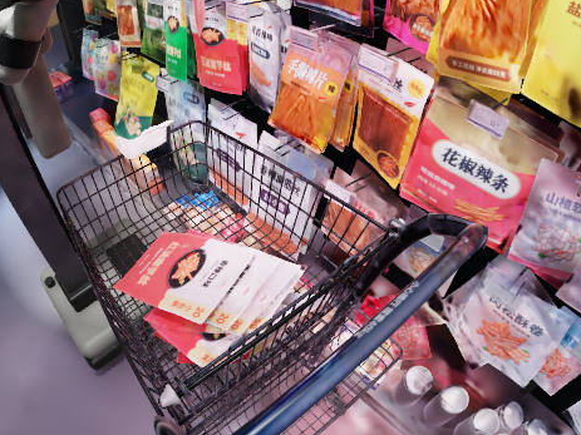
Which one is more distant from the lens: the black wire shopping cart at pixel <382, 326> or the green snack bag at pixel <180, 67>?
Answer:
The green snack bag.
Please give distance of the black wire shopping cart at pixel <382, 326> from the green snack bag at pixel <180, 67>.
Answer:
42.3 inches.
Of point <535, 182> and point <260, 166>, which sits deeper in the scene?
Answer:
Point <260, 166>.
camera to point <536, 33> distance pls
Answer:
21.2 inches.
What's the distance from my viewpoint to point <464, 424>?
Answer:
40.7 inches.
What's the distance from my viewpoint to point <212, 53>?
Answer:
43.0 inches.
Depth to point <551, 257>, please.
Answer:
26.9 inches.
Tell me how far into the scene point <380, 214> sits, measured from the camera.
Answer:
41.0 inches.
